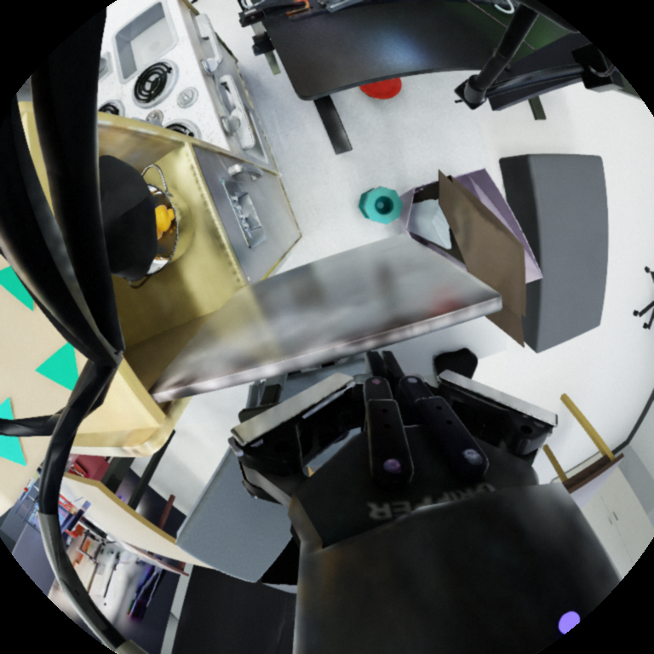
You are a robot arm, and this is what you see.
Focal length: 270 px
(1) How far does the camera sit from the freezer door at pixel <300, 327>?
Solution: The camera is 17.5 centimetres from the freezer door at pixel <300, 327>.
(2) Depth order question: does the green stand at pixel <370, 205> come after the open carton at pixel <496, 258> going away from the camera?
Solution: yep
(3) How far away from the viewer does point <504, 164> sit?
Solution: Approximately 81.6 centimetres.
